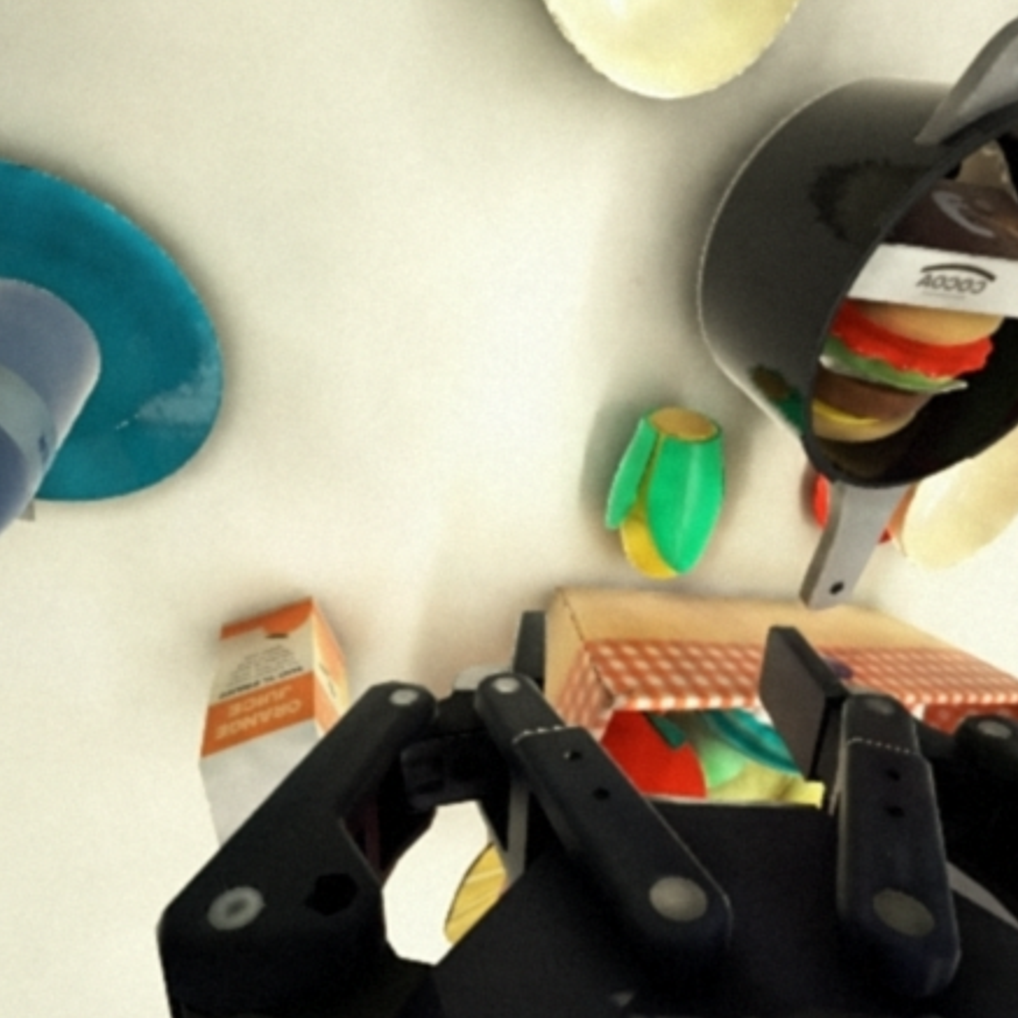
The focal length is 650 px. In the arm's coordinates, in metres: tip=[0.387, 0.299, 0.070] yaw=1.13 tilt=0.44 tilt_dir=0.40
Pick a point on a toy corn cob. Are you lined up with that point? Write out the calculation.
Toy corn cob: pixel (688, 495)
Where the gripper would land: (527, 449)
Error right in the image ≈ 0.053 m
Error up in the image ≈ -0.005 m
Image right, in the arm's axes = (cos(yaw), sin(yaw)) = (cos(1.13), sin(1.13)) = (0.427, 0.904)
Image up, in the arm's axes = (-sin(yaw), cos(yaw)) = (-0.904, 0.427)
Move = error right · image right + error up · image up = 0.053 · (0.427, 0.904) + (-0.005) · (-0.904, 0.427) = (0.027, 0.046) m
Target = tip + move = (0.387, 0.299) + (0.027, 0.046) = (0.414, 0.345) m
Distance to move = √(0.027² + 0.046²) = 0.053 m
Lined up (within 0.02 m)? 0.053 ≥ 0.02, so no
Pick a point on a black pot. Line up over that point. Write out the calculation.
Black pot: pixel (751, 294)
Where the gripper would land: (527, 449)
Error right in the image ≈ 0.056 m
Error up in the image ≈ 0.071 m
Image right, in the arm's axes = (cos(yaw), sin(yaw)) = (cos(1.13), sin(1.13)) = (0.427, 0.904)
Image up, in the arm's axes = (-sin(yaw), cos(yaw)) = (-0.904, 0.427)
Move = error right · image right + error up · image up = 0.056 · (0.427, 0.904) + 0.071 · (-0.904, 0.427) = (-0.040, 0.081) m
Target = tip + move = (0.387, 0.299) + (-0.040, 0.081) = (0.347, 0.380) m
Distance to move = √((-0.040)² + 0.081²) = 0.090 m
Already lined up (within 0.02 m)? 0.090 ≥ 0.02, so no
